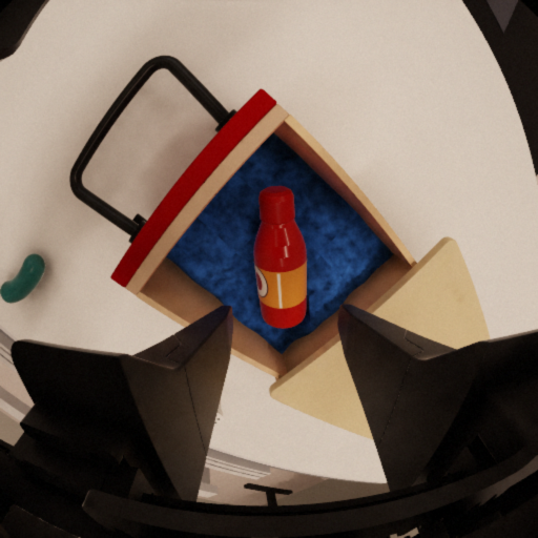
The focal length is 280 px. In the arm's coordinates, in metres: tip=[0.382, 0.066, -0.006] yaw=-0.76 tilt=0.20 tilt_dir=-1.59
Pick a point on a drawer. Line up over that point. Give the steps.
Drawer: pixel (151, 250)
Going straight down, the gripper lands at: (272, 276)
Error right in the image ≈ -0.056 m
Error up in the image ≈ 0.021 m
Image right, in the arm's axes = (cos(yaw), sin(yaw)) = (cos(-0.76), sin(-0.76)) = (0.725, -0.689)
Image up, in the arm's axes = (-sin(yaw), cos(yaw)) = (0.689, 0.725)
Move = error right × image right + error up × image up = -0.056 × (0.725, -0.689) + 0.021 × (0.689, 0.725) = (-0.026, 0.054) m
New position = tip + move = (0.382, 0.066) + (-0.026, 0.054) = (0.356, 0.120) m
Length of the move = √((-0.026)² + 0.054²) = 0.060 m
Lined up already (within 0.02 m)? 0.060 ≥ 0.02, so no
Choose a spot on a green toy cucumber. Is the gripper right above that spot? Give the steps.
Green toy cucumber: pixel (20, 290)
Going straight down, the gripper lands at: (272, 276)
Error right in the image ≈ -0.222 m
Error up in the image ≈ -0.034 m
Image right, in the arm's axes = (cos(yaw), sin(yaw)) = (cos(-0.76), sin(-0.76)) = (0.725, -0.689)
Image up, in the arm's axes = (-sin(yaw), cos(yaw)) = (0.689, 0.725)
Move = error right × image right + error up × image up = -0.222 × (0.725, -0.689) + (-0.034) × (0.689, 0.725) = (-0.184, 0.128) m
New position = tip + move = (0.382, 0.066) + (-0.184, 0.128) = (0.198, 0.194) m
Length of the move = √((-0.184)² + 0.128²) = 0.224 m
Lined up (within 0.02 m)? 0.224 ≥ 0.02, so no
